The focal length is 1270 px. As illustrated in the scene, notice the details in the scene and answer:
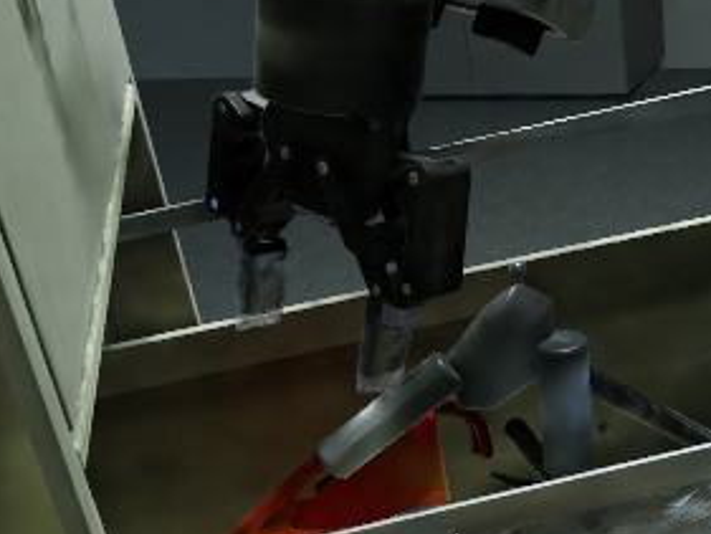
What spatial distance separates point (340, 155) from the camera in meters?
0.552

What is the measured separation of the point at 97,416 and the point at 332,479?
0.154 m

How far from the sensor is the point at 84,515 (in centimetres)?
31.1

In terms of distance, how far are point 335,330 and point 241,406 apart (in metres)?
0.068

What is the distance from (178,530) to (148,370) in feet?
0.344

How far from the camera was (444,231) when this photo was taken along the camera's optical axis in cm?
52.7

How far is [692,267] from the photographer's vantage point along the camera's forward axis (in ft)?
2.288

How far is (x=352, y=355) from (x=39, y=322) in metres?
0.395

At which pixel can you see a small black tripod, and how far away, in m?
[492, 353], 0.507 m

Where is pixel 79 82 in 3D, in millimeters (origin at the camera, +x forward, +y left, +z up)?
(464, 98, 65)

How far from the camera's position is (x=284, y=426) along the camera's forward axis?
70.8 centimetres

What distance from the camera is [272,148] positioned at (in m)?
0.585

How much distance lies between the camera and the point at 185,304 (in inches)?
27.21

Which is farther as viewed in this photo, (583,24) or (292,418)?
(292,418)

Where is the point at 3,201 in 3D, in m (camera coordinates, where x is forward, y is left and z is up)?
(0.302, 0.082, 0.015)

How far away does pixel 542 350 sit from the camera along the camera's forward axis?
507mm
